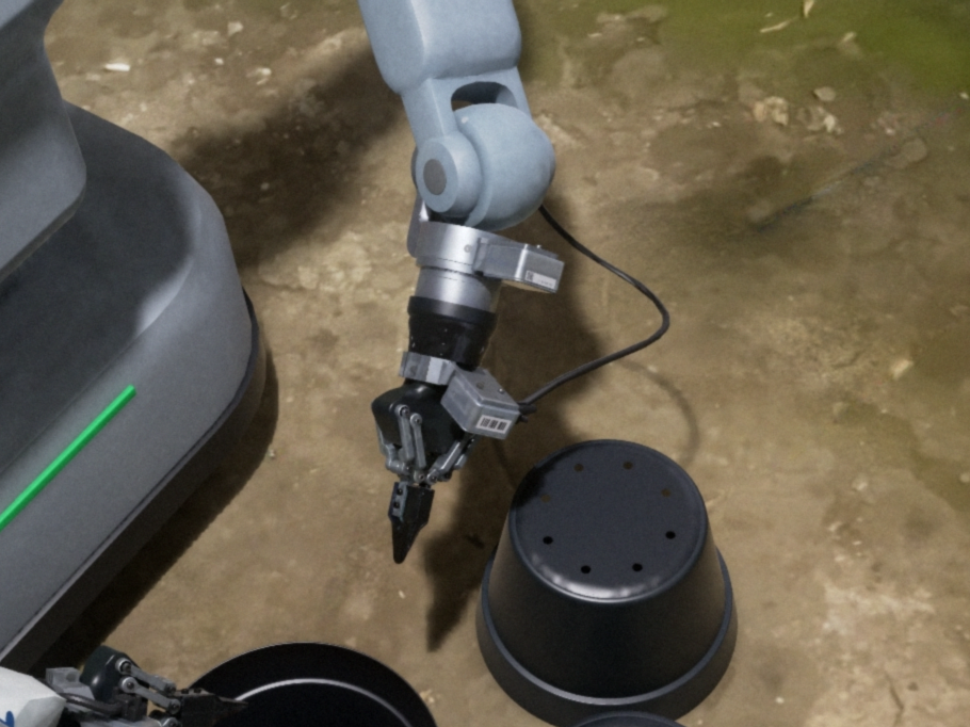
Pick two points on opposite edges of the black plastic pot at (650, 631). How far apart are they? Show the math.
True size ≈ 20.6 cm
Edge pixels: (479, 591), (728, 572)
Size in pixels = √((728 − 479)² + (591 − 572)²) = 250 px
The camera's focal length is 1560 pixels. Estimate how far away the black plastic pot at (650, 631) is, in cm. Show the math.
Depth = focal length × true size / size in pixels = 1560 × 20.6 / 250 = 128.5 cm
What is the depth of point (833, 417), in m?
1.45
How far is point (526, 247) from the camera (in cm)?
109.4
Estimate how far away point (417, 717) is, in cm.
115.5
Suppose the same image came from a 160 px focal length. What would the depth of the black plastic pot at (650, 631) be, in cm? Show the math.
Depth = focal length × true size / size in pixels = 160 × 20.6 / 250 = 13.2 cm
